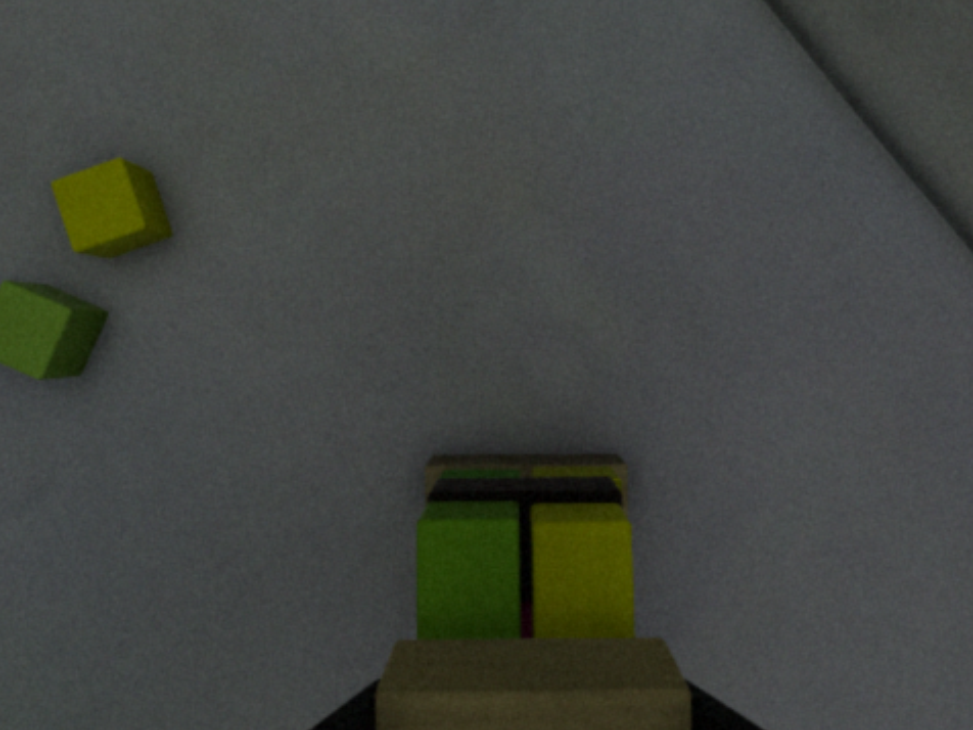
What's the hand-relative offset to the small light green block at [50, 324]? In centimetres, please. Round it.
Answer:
That's 17 cm left, 8 cm up and 7 cm forward.
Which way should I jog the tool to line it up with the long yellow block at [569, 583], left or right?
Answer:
I'm going with right.
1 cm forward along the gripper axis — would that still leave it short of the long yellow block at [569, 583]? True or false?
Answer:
True
